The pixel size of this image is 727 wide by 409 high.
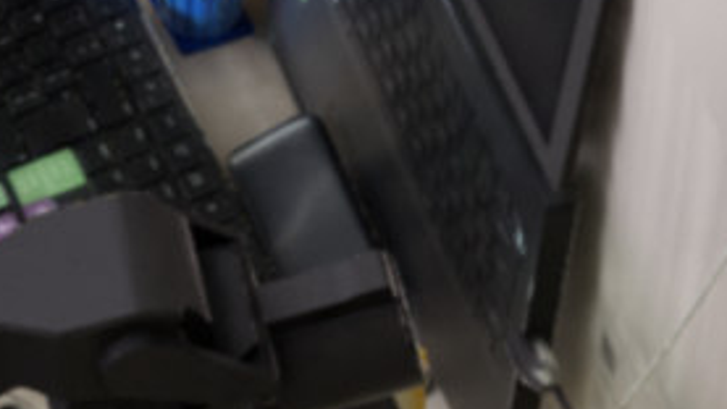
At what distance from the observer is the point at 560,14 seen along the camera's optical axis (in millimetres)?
2157

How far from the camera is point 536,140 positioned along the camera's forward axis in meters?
2.21

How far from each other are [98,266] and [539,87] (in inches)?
13.71

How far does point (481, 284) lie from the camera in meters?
2.32

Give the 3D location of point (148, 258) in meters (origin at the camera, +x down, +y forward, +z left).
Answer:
(0.021, 1.913, 0.084)

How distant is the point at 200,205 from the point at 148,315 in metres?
0.57

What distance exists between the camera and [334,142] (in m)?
2.51

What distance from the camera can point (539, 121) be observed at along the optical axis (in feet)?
7.24

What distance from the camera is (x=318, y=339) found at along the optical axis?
1961mm

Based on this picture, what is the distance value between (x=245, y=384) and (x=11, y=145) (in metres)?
0.58

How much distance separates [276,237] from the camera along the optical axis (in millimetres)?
2469

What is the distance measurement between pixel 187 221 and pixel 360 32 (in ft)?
1.55

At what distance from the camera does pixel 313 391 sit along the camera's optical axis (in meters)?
1.97

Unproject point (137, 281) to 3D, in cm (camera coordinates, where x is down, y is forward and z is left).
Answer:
(3.0, 190.5, 8.7)

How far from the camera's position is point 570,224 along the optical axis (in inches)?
87.56

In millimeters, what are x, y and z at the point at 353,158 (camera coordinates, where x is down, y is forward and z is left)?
(-23, 2481, 5)
